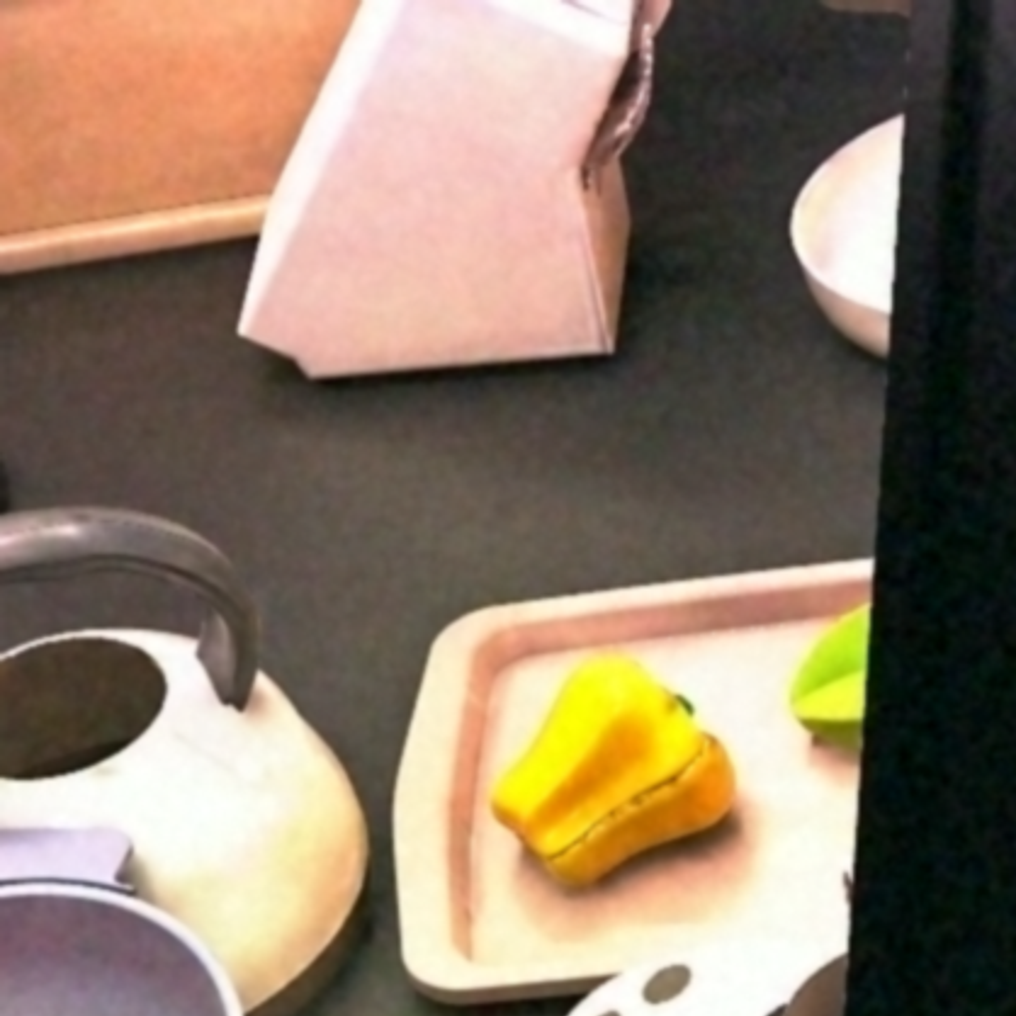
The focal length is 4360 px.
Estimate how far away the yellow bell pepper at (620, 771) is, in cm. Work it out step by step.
Real size ~ 5.5 cm
Endpoints: (538, 857), (689, 700)
Size in the image = sqrt((689 - 538)**2 + (857 - 700)**2) = 218 px
Distance = focal length * real size / size in the image = 4360 * 5.5 / 218 = 110.0 cm
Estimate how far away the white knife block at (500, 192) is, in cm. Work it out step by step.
Real size ~ 10.2 cm
Endpoints: (275, 187), (626, 195)
Size in the image = sqrt((626 - 275)**2 + (195 - 187)**2) = 351 px
Distance = focal length * real size / size in the image = 4360 * 10.2 / 351 = 126.7 cm
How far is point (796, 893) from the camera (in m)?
1.055
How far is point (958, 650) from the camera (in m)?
0.654
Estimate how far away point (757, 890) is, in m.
1.057
